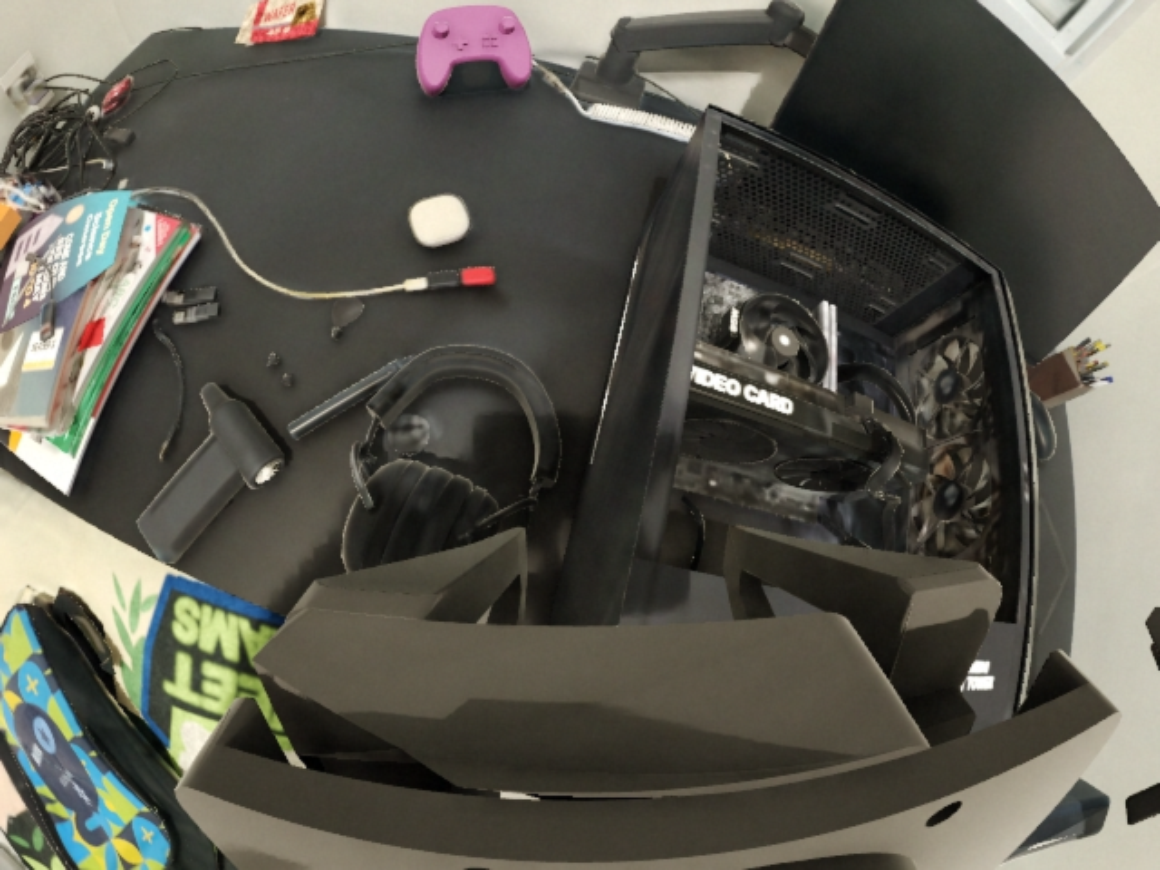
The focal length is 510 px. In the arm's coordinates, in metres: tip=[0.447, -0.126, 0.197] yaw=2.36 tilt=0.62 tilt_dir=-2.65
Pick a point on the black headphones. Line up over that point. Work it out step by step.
Black headphones: pixel (385, 513)
Going straight down, the gripper lands at: (523, 567)
Gap right in the image ≈ -0.100 m
Gap up in the image ≈ 0.029 m
Image right, in the arm's axes = (cos(yaw), sin(yaw)) = (cos(2.36), sin(2.36)) = (-0.710, 0.704)
Image up, in the arm's axes = (-sin(yaw), cos(yaw)) = (-0.704, -0.710)
Move = gap right × image right + gap up × image up = -0.100 × (-0.710, 0.704) + 0.029 × (-0.704, -0.710) = (0.051, -0.091) m
New position = tip + move = (0.447, -0.126) + (0.051, -0.091) = (0.498, -0.217) m
Length of the move = √(0.051² + (-0.091)²) = 0.104 m
Lined up before the move (within 0.02 m)? 0.104 ≥ 0.02, so no
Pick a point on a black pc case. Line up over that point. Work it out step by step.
Black pc case: pixel (637, 542)
Going straight down, the gripper lands at: (523, 567)
Gap right in the image ≈ 0.033 m
Gap up in the image ≈ 0.009 m
Image right, in the arm's axes = (cos(yaw), sin(yaw)) = (cos(2.36), sin(2.36)) = (-0.710, 0.704)
Image up, in the arm's axes = (-sin(yaw), cos(yaw)) = (-0.704, -0.710)
Move = gap right × image right + gap up × image up = 0.033 × (-0.710, 0.704) + 0.009 × (-0.704, -0.710) = (-0.030, 0.017) m
New position = tip + move = (0.447, -0.126) + (-0.030, 0.017) = (0.417, -0.109) m
Length of the move = √((-0.030)² + 0.017²) = 0.034 m
Lined up before the move (within 0.02 m)? 0.034 ≥ 0.02, so no
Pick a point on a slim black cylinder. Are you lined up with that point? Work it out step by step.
Slim black cylinder: pixel (370, 388)
Going straight down, the gripper lands at: (523, 567)
Gap right in the image ≈ -0.137 m
Gap up in the image ≈ 0.142 m
Image right, in the arm's axes = (cos(yaw), sin(yaw)) = (cos(2.36), sin(2.36)) = (-0.710, 0.704)
Image up, in the arm's axes = (-sin(yaw), cos(yaw)) = (-0.704, -0.710)
Move = gap right × image right + gap up × image up = -0.137 × (-0.710, 0.704) + 0.142 × (-0.704, -0.710) = (-0.003, -0.197) m
New position = tip + move = (0.447, -0.126) + (-0.003, -0.197) = (0.444, -0.323) m
Length of the move = √((-0.003)² + (-0.197)²) = 0.197 m
Lined up (within 0.02 m)? 0.197 ≥ 0.02, so no
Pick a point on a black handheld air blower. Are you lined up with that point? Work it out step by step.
Black handheld air blower: pixel (171, 510)
Going straight down, the gripper lands at: (523, 567)
Gap right in the image ≈ -0.304 m
Gap up in the image ≈ 0.022 m
Image right, in the arm's axes = (cos(yaw), sin(yaw)) = (cos(2.36), sin(2.36)) = (-0.710, 0.704)
Image up, in the arm's axes = (-sin(yaw), cos(yaw)) = (-0.704, -0.710)
Move = gap right × image right + gap up × image up = -0.304 × (-0.710, 0.704) + 0.022 × (-0.704, -0.710) = (0.200, -0.230) m
New position = tip + move = (0.447, -0.126) + (0.200, -0.230) = (0.647, -0.356) m
Length of the move = √(0.200² + (-0.230)²) = 0.305 m
Lined up (within 0.02 m)? 0.305 ≥ 0.02, so no
